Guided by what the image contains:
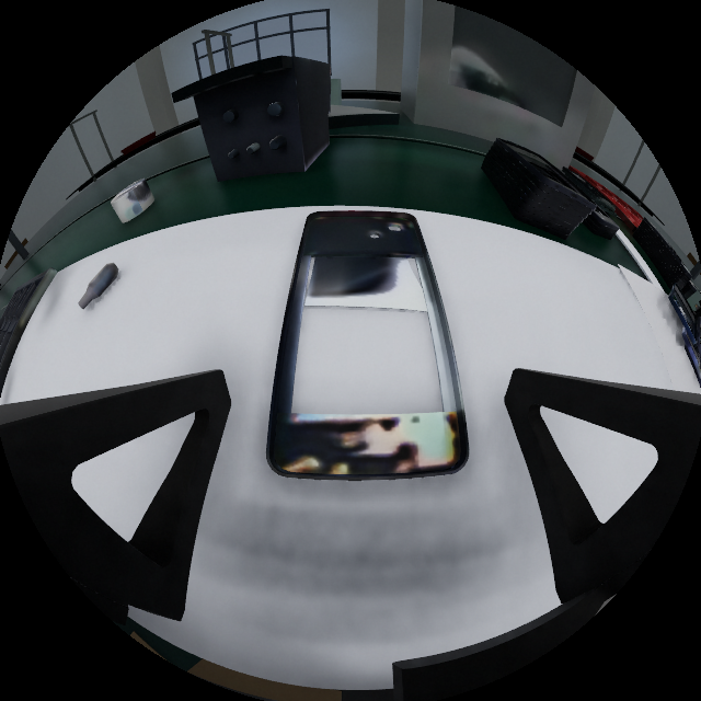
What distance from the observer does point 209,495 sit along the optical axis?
7.9cm

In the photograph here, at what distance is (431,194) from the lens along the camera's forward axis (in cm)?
19.8

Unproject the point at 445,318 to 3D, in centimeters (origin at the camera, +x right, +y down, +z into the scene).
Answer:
(4.5, -1.5, 11.1)

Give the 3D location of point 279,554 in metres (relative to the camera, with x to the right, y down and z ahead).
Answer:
(-0.027, 0.078, 0.069)

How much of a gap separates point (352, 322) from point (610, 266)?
1.041 ft

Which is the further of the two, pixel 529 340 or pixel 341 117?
pixel 341 117

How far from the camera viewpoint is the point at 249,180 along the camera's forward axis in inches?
8.90

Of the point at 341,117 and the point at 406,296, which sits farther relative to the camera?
the point at 341,117

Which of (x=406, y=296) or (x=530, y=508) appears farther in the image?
(x=406, y=296)

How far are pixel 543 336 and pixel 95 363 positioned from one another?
292 mm

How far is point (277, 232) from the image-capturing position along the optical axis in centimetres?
15.7

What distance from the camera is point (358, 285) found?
5.07 inches

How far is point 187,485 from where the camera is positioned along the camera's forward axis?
50 mm

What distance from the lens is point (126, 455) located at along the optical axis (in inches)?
3.26

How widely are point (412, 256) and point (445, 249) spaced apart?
0.095 ft

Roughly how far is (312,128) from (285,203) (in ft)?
0.440

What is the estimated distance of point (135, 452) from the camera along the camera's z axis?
8.4 centimetres
